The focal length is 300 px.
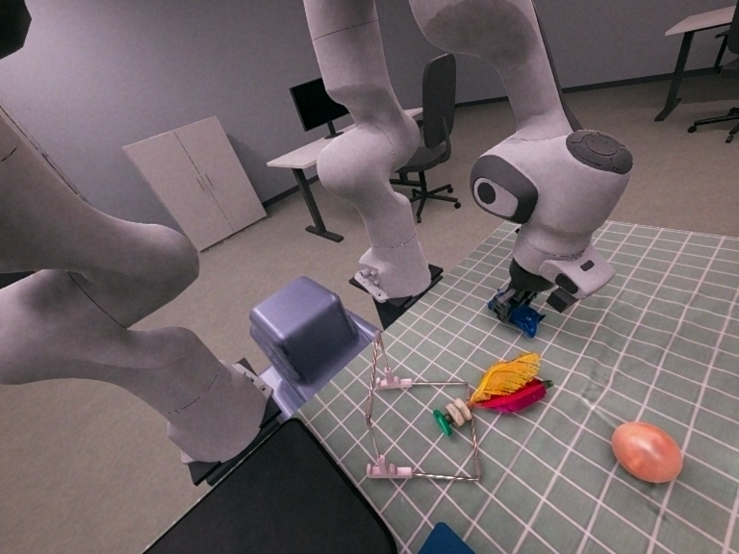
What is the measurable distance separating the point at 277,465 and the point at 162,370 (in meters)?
0.24

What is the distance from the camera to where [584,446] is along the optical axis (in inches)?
15.68

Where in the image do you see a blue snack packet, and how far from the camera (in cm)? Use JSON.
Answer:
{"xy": [520, 315], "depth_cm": 55.8}

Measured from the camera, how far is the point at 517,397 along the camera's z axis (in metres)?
0.45

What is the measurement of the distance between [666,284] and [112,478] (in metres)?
2.17

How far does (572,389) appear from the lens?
0.46 metres

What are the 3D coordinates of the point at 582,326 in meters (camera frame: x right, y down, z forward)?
(0.386, 0.090, 0.538)

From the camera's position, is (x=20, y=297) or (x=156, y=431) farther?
(x=156, y=431)

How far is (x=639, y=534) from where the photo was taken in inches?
12.71

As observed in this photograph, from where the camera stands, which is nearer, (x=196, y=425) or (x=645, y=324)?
(x=196, y=425)

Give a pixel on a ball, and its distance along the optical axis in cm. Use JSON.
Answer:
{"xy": [631, 446], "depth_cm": 34.4}

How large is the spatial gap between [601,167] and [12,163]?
0.54m

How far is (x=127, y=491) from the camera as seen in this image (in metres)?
1.32

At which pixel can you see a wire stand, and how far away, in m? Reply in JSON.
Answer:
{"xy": [384, 466], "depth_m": 0.408}

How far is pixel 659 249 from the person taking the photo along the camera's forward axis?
638 mm

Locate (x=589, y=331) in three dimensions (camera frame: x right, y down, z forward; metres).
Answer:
(0.389, 0.096, 0.525)

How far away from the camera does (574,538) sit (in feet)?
1.09

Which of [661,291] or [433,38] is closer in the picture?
[433,38]

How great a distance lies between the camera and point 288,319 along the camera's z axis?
743 millimetres

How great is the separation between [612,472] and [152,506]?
1.65m
